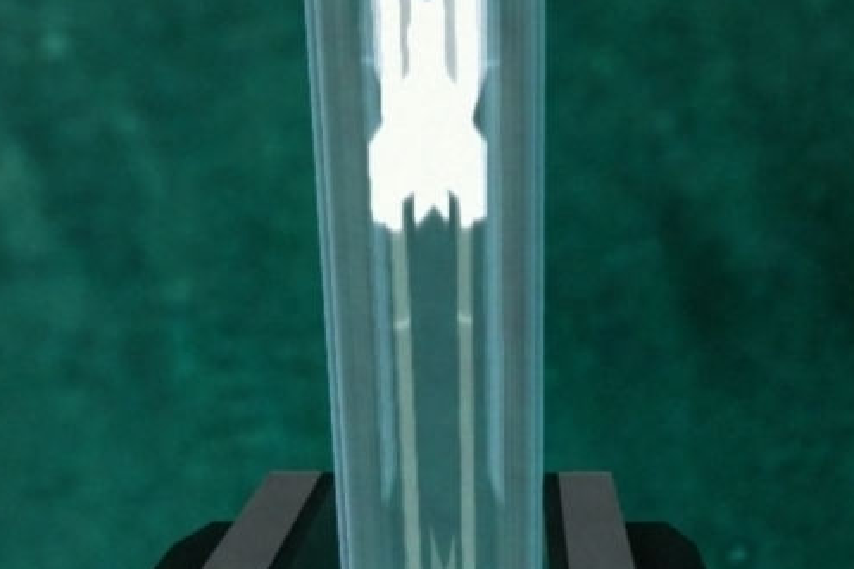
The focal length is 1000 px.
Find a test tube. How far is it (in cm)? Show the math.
Position in the image: (435, 347)
Edges: (329, 396), (543, 396)
Apparent size = 543 - 329 = 214 px
True size: about 1.8 cm
Distance from the camera = focal length * true size / apparent size = 1000 * 1.8 / 214 = 8.4 cm
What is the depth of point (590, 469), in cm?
18.5
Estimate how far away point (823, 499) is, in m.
0.186
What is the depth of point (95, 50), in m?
0.163
